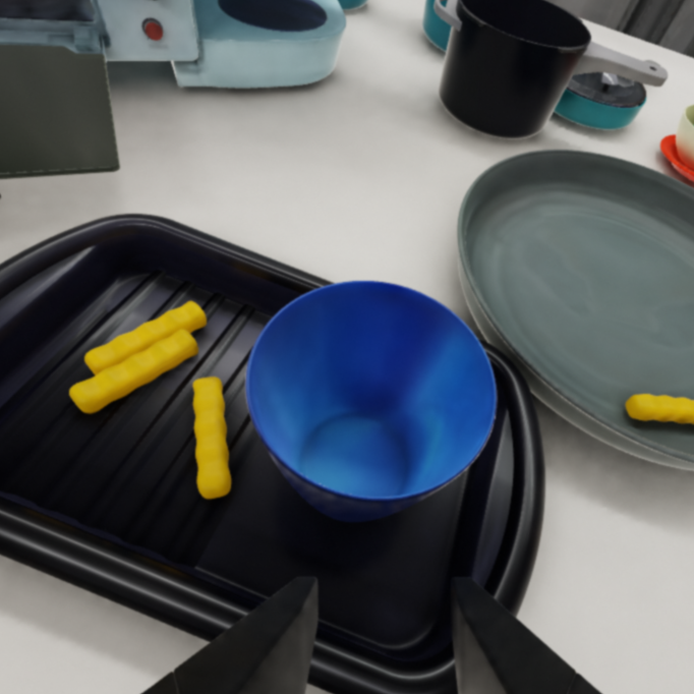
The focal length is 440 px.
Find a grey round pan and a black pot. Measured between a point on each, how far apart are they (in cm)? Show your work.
Grey round pan: pixel (600, 263), depth ≈ 31.5 cm
Black pot: pixel (502, 63), depth ≈ 34.1 cm
Offset in the image plane ≈ 17.3 cm
Depth offset = 34.1 - 31.5 = 2.6 cm
Straight-line distance = √(offset in the image plane² + depth offset²) = √(17.3² + 2.6²) = 17.5 cm
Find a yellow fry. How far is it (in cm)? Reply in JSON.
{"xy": [96, 359], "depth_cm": 18.9}
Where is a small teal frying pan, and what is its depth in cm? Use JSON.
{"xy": [608, 116], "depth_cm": 42.6}
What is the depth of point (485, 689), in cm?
6.2
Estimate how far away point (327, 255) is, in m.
0.274
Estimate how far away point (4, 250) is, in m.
0.231
